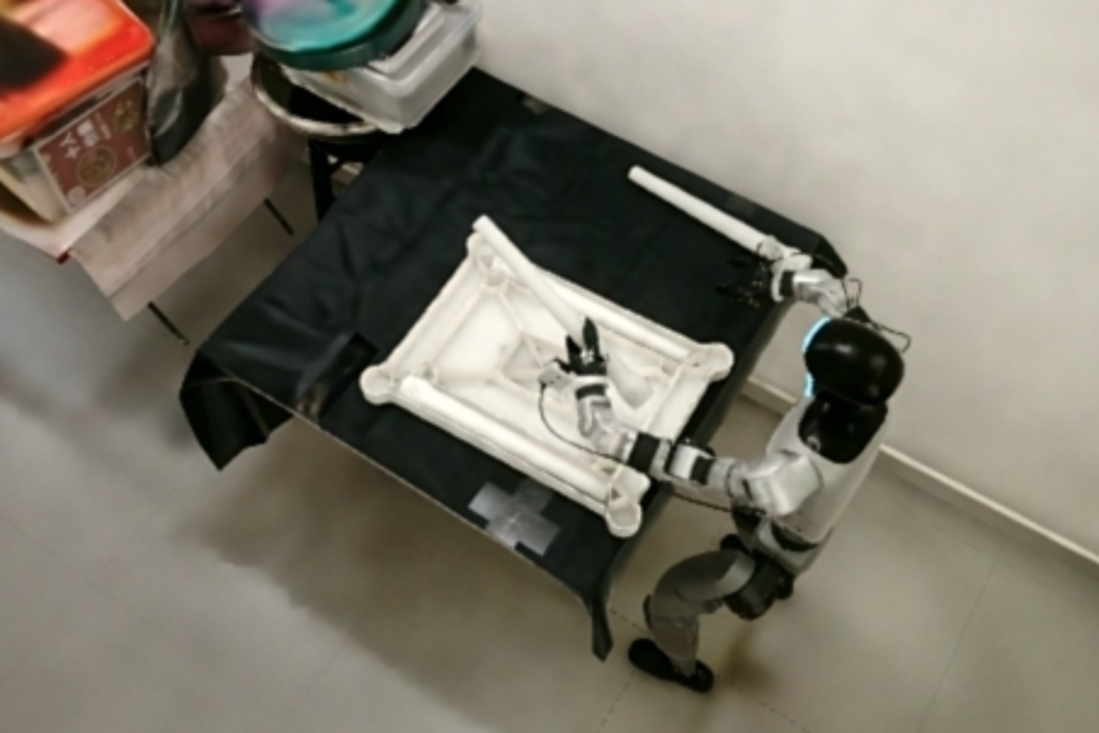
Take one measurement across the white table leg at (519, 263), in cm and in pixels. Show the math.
Physical span ~ 26.4 cm
Endpoints: (479, 218), (581, 333)
Span in the image = sqrt((581 - 479)**2 + (333 - 218)**2) = 154 px
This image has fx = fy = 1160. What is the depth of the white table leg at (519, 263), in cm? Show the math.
Distance = focal length * physical span / span in the image = 1160 * 26.4 / 154 = 198.9 cm
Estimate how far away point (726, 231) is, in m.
2.39
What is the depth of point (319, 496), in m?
2.92
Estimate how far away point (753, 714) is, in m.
2.62
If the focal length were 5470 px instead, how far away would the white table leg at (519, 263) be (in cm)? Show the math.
Distance = focal length * physical span / span in the image = 5470 * 26.4 / 154 = 937.7 cm
